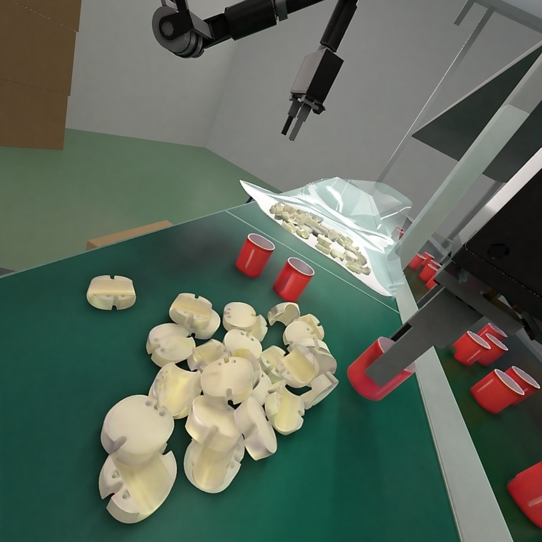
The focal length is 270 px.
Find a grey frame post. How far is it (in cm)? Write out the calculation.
Pixel: (465, 166)
Edge pixels: (463, 155), (483, 170)
Span in pixels = √((483 − 463)² + (170 − 155)²) = 25 px
Physical span ≈ 4.9 cm
Distance = focal length × physical span / span in pixels = 270 × 4.9 / 25 = 52.9 cm
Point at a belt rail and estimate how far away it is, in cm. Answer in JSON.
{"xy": [459, 460], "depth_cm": 19.5}
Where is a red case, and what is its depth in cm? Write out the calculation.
Pixel: (486, 393)
Edge pixels: (480, 404), (512, 379)
Span in pixels = √((512 − 480)² + (404 − 379)²) = 41 px
Physical span ≈ 4.7 cm
Distance = focal length × physical span / span in pixels = 270 × 4.7 / 41 = 31.0 cm
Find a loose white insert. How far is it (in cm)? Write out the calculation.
Pixel: (123, 429)
Edge pixels: (113, 406), (157, 451)
Span in pixels = √((157 − 113)² + (451 − 406)²) = 63 px
Physical span ≈ 2.8 cm
Distance = focal length × physical span / span in pixels = 270 × 2.8 / 63 = 12.0 cm
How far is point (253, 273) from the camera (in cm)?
27.8
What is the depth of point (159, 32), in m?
0.479
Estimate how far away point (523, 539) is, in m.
0.176
